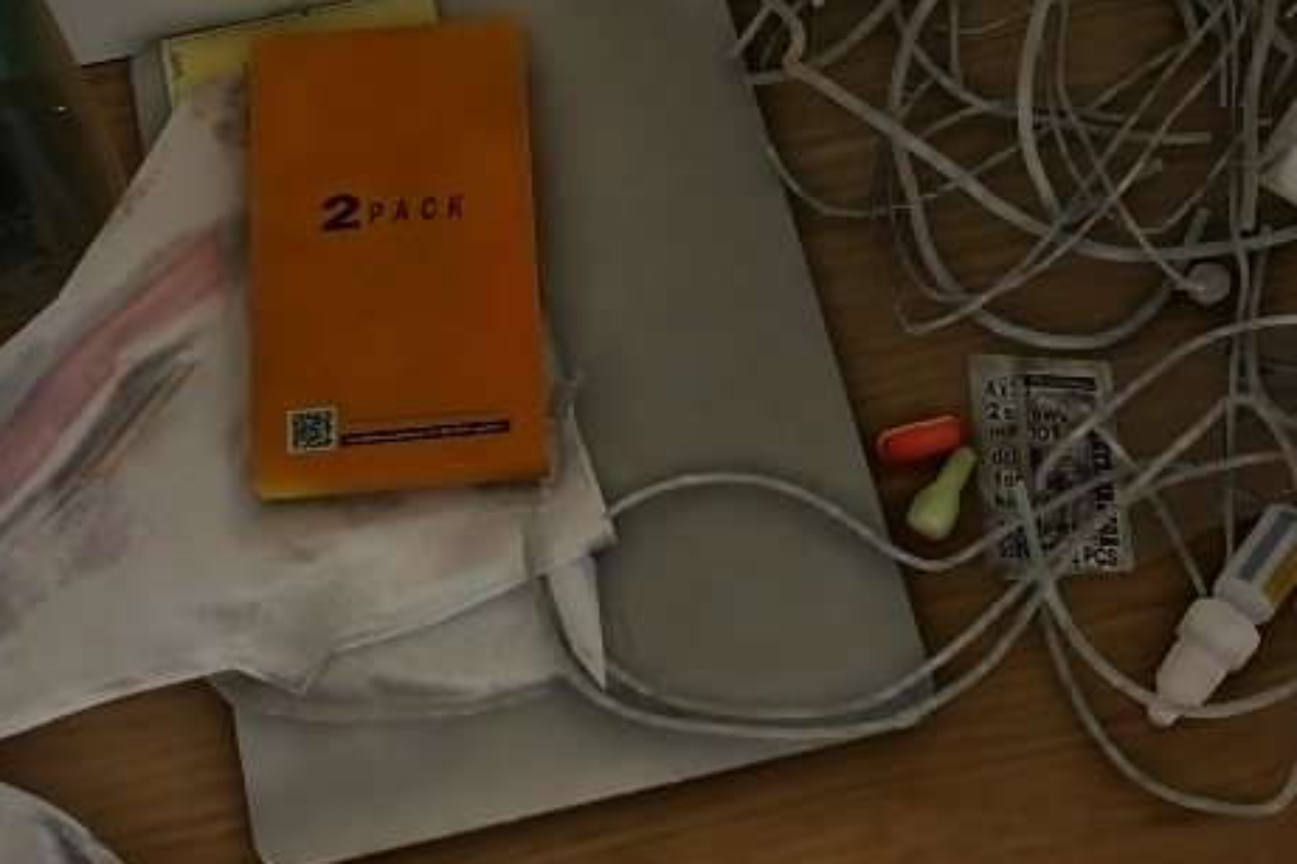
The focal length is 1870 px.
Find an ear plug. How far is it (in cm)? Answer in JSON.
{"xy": [887, 443], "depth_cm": 62.1}
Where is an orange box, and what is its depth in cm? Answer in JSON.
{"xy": [412, 147], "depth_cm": 63.8}
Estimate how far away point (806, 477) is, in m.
0.61
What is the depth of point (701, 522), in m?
0.61
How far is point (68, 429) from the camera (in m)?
0.60
